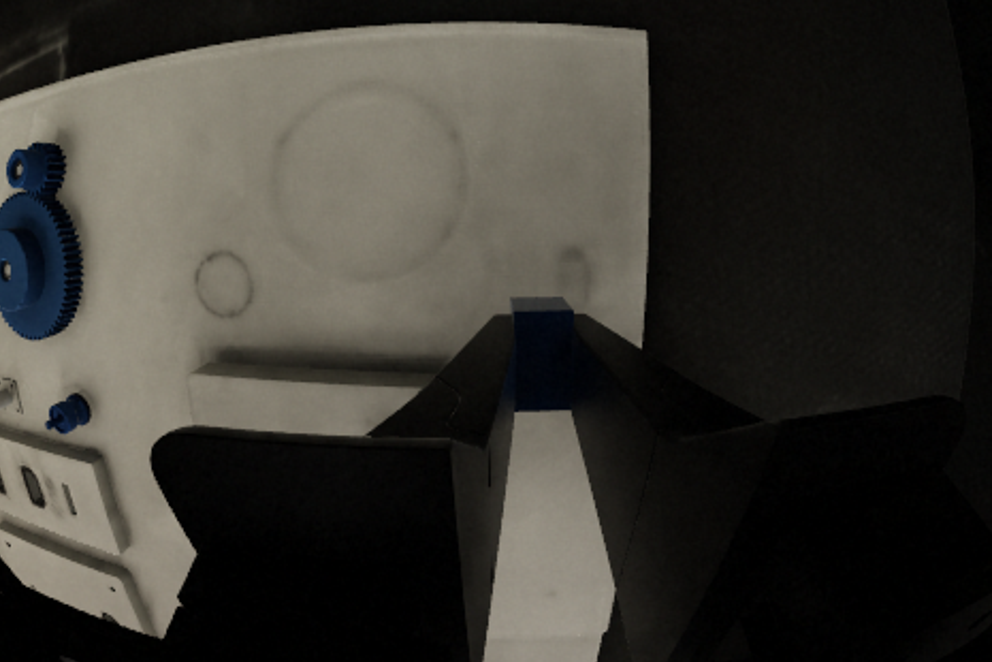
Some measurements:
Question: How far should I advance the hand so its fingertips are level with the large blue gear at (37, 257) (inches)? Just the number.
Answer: 1.6

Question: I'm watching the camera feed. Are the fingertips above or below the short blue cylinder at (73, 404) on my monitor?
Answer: above

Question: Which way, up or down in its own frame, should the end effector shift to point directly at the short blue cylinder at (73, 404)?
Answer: down

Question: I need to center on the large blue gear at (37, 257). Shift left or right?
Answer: left

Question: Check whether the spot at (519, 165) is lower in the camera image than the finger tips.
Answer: no

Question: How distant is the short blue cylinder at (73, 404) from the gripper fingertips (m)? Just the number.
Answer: 0.194

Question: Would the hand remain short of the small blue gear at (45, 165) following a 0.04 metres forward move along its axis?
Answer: yes

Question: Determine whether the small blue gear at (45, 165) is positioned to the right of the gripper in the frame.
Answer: no

